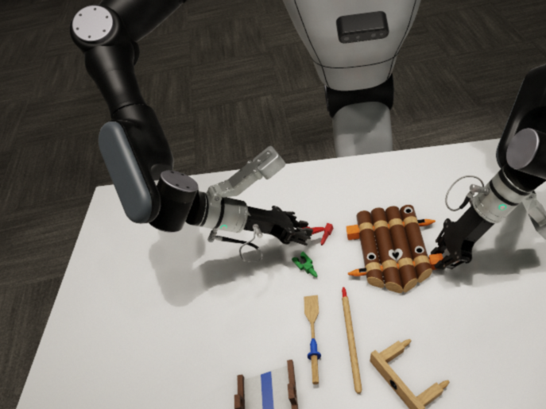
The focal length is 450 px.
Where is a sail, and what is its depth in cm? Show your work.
Location: (269, 395)
Endpoints: (234, 405), (297, 398)
Size in the image = √((297 - 234)² + (405 - 398)²) = 63 px
True size ≈ 9.6 cm
Depth = focal length · true size / size in the image = 450 · 9.6 / 63 = 68.6 cm
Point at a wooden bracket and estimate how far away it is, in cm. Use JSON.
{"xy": [435, 388], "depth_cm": 69.6}
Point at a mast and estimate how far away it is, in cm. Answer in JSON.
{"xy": [352, 356], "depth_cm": 74.7}
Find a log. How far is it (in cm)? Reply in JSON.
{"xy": [359, 230], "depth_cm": 89.8}
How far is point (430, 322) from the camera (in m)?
0.78
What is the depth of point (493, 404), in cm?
69.0
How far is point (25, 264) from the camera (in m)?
1.96
